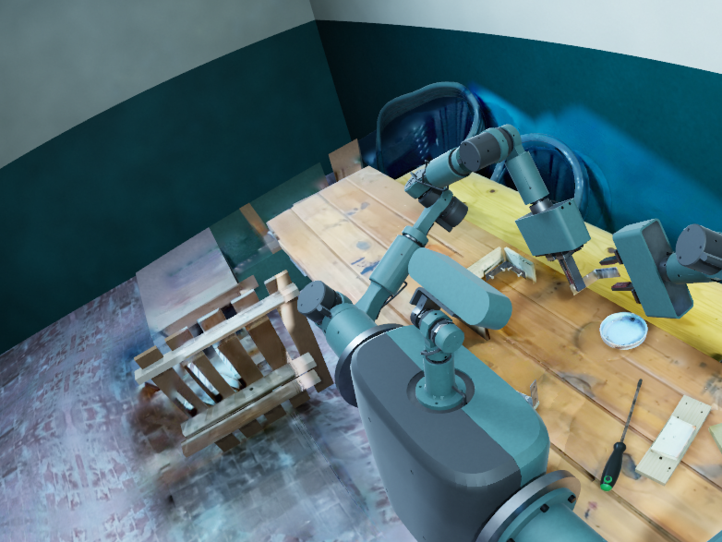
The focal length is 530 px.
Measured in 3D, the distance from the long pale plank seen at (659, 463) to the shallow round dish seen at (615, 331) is 32.7 centimeters.
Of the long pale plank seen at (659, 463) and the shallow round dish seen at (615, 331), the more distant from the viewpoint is the shallow round dish.
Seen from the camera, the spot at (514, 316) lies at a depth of 112.7 centimeters.
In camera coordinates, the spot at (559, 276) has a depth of 117.6 centimeters.
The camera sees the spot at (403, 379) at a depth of 72.7 centimeters.
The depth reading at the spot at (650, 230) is 68.5 centimeters.
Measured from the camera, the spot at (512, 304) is 115.8 centimeters away.
